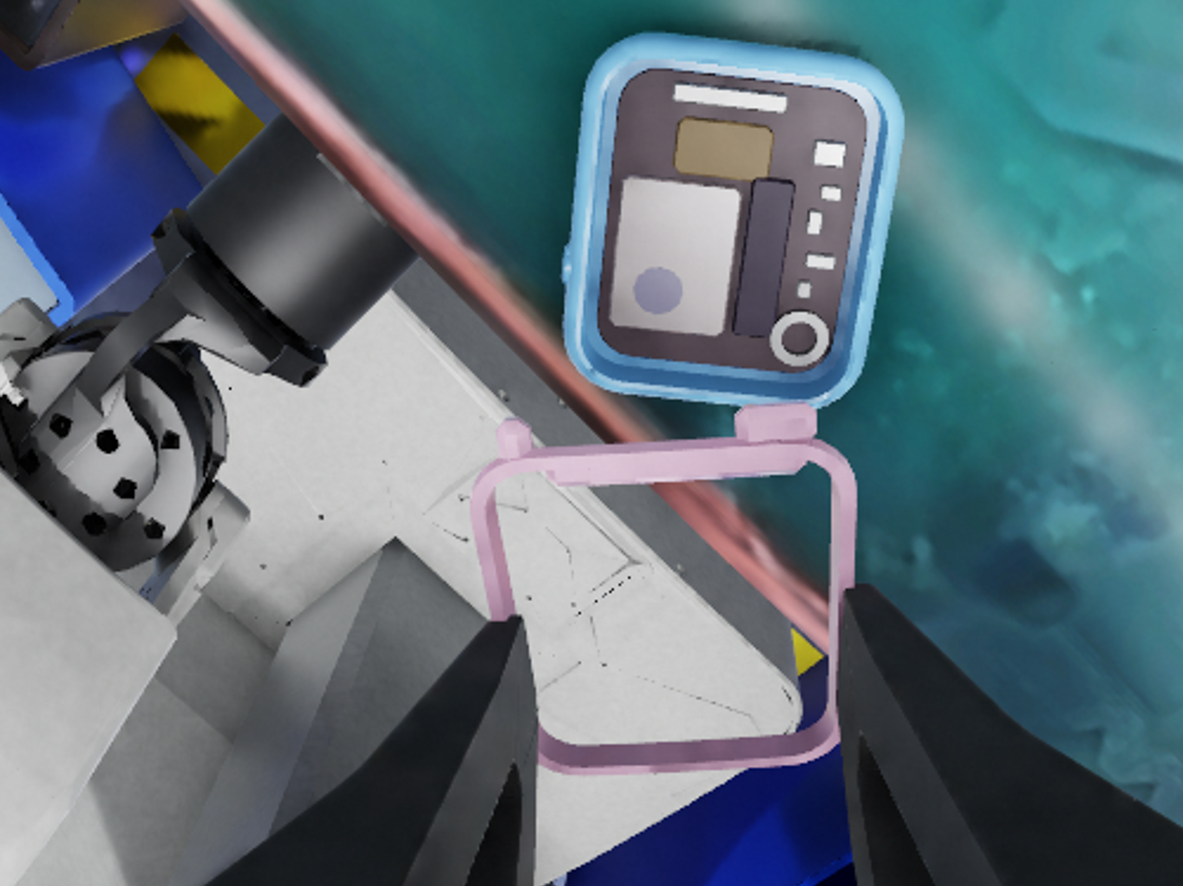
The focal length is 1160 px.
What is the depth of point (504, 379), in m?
0.739
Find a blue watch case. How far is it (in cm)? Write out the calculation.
Position in the image: (721, 272)
Endpoints: (707, 401), (753, 43)
Size in pixels = √((753 − 707)² + (401 − 43)²) = 361 px
Physical size ≈ 4.6 cm
Depth = focal length × physical size ÷ size in pixels = 1160 × 4.6 ÷ 361 = 14.8 cm
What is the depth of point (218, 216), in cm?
28.3
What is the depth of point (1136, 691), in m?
0.178
